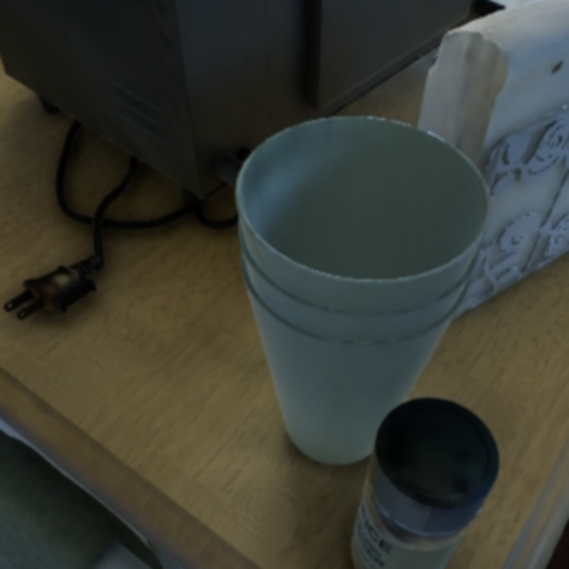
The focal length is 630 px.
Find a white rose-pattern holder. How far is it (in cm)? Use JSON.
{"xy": [521, 232], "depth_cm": 37.3}
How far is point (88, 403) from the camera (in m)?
0.347
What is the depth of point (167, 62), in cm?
35.8
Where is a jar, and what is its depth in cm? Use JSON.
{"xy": [398, 559], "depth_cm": 24.9}
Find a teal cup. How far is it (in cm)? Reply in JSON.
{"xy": [359, 232], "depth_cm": 28.7}
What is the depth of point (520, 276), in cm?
41.7
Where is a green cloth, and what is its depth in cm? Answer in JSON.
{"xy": [67, 528], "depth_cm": 38.2}
